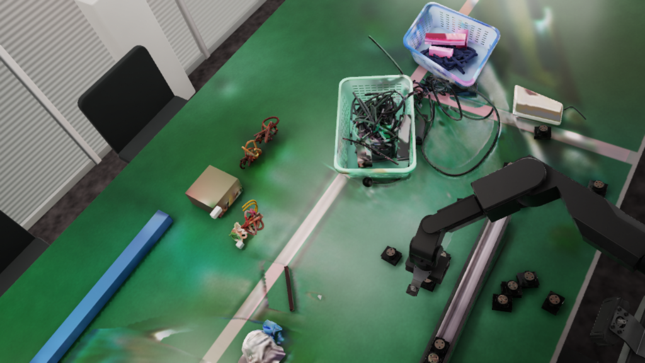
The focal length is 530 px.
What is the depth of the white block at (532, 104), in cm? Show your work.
Physical size ≈ 16.5 cm
Edges: (513, 100), (562, 111)
Size in pixels = sqrt((562 - 513)^2 + (111 - 100)^2) = 50 px
Distance = focal length * physical size / size in pixels = 530 * 16.5 / 50 = 174.9 cm
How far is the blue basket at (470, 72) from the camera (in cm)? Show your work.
Physical size ≈ 27.3 cm
Edges: (431, 73), (465, 15)
Size in pixels = sqrt((465 - 431)^2 + (73 - 15)^2) = 67 px
Distance = focal length * physical size / size in pixels = 530 * 27.3 / 67 = 216.0 cm
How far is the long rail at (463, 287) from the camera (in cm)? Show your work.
Physical size ≈ 7.1 cm
Edges: (455, 284), (478, 294)
Size in pixels = sqrt((478 - 455)^2 + (294 - 284)^2) = 25 px
Distance = focal length * physical size / size in pixels = 530 * 7.1 / 25 = 150.5 cm
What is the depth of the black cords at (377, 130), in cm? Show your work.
Physical size ≈ 25.8 cm
Edges: (374, 162), (383, 92)
Size in pixels = sqrt((383 - 374)^2 + (162 - 92)^2) = 71 px
Distance = focal length * physical size / size in pixels = 530 * 25.8 / 71 = 192.6 cm
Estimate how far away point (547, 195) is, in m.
1.241
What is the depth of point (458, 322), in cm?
145.6
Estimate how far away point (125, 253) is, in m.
1.797
